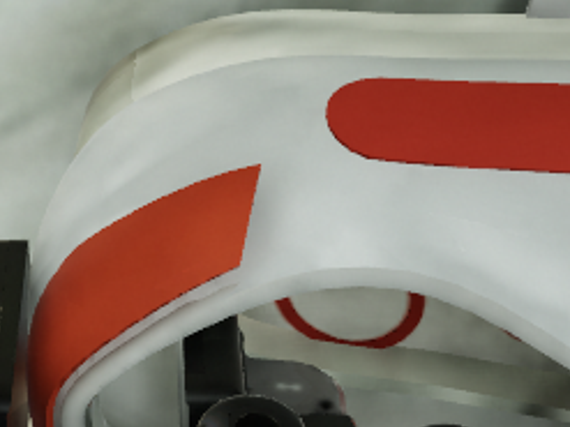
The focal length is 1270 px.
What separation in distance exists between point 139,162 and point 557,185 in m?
0.053

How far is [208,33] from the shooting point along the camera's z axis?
199 mm

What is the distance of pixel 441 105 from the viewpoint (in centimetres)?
16.6

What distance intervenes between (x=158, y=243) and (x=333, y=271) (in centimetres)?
2.2

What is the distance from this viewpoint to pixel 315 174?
0.161 metres

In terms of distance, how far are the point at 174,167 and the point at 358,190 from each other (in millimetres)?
24

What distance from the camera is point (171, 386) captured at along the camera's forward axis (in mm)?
201

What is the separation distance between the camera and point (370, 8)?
0.218m

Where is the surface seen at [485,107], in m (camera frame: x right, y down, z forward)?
(0.026, -0.014, 0.166)

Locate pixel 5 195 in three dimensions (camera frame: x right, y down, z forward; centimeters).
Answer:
(-5.2, -0.3, 23.5)

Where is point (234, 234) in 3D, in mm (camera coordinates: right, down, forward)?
(-6, 2, 154)

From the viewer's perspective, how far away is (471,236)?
0.161 meters

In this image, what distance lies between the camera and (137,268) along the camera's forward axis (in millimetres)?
153

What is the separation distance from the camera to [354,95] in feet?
0.548

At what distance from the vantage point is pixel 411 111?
0.165 meters
